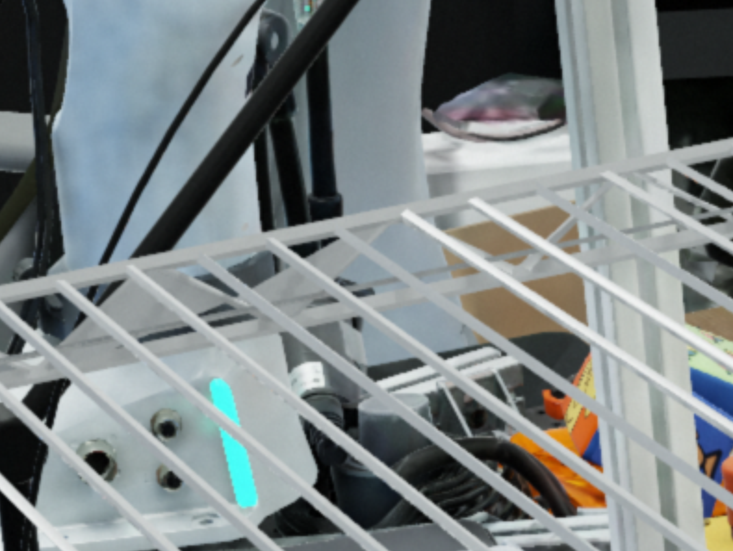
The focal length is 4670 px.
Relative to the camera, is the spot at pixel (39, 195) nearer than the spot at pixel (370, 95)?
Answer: Yes.
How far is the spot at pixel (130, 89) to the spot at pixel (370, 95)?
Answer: The distance separating the spot at pixel (130, 89) and the spot at pixel (370, 95) is roughly 0.80 m.
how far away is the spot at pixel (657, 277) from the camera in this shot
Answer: From the viewpoint of this photo, the spot at pixel (657, 277) is 2.34 m away.
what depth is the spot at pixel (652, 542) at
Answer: The camera depth at the spot at pixel (652, 542) is 2.38 m.
